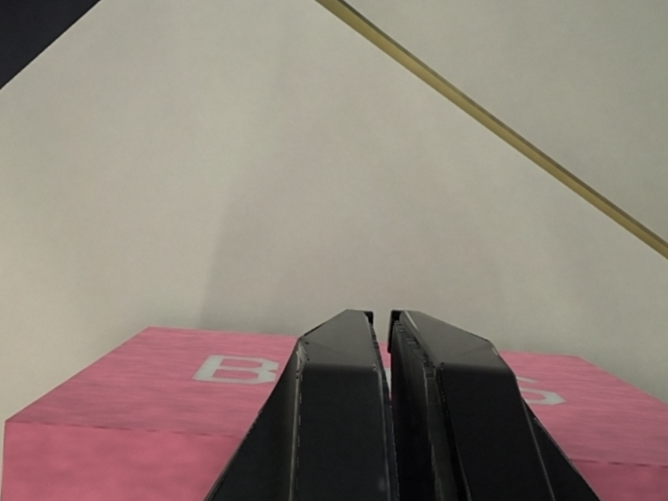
Question: I'm trying to tell which is farther from the camera, pixel (54, 400) or pixel (475, 135).
Answer: Pixel (475, 135)

Question: In terms of depth, which comes first from the camera: pixel (449, 148) or pixel (125, 360)?
Answer: Pixel (125, 360)

Question: what is distance of pixel (538, 302) to the camera
No need to be exact.
Answer: 23 centimeters

Question: Estimate how far from the lens pixel (172, 250) is. No need to be exact.
Answer: 23 centimeters

Question: I want to know how far pixel (475, 135) is from pixel (125, 360). No need to be exact.
Answer: 14 centimeters

Question: Pixel (53, 237) closer than 15 centimeters to the lens?
Answer: No

Question: How far would I have to move to get from pixel (449, 148) to pixel (53, 237) in a straight line? No need to be exact.
Answer: 12 centimeters

Question: distance from pixel (54, 400) to pixel (538, 302)? No need to be exact.
Answer: 15 centimeters

